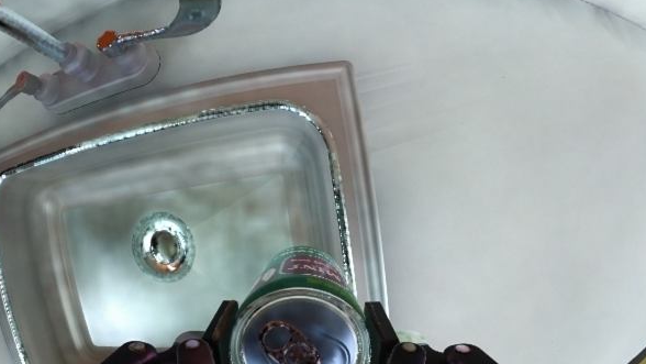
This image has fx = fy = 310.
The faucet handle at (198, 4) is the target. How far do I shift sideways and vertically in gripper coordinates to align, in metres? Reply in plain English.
The in-plane displacement from the gripper axis to the faucet handle at (198, 4) amounts to 0.064 metres left and 0.172 metres up.
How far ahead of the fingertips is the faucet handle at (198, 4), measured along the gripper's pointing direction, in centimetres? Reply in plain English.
Counting only the direction the gripper points, the faucet handle at (198, 4) is ahead of the jaw tips by 3.7 centimetres.
